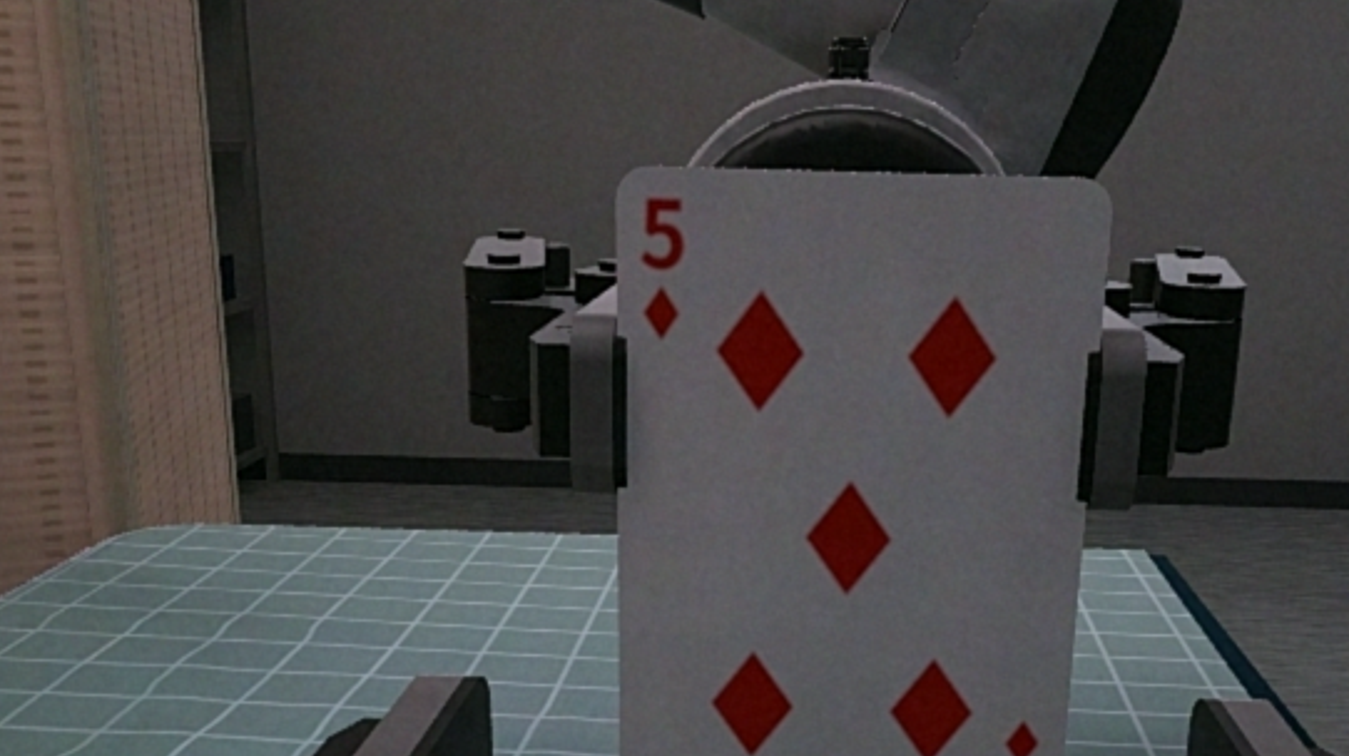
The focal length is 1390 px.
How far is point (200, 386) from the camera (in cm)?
136.3
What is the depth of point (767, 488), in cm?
16.4
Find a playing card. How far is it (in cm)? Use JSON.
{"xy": [864, 622], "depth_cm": 16.7}
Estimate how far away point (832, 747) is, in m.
0.172
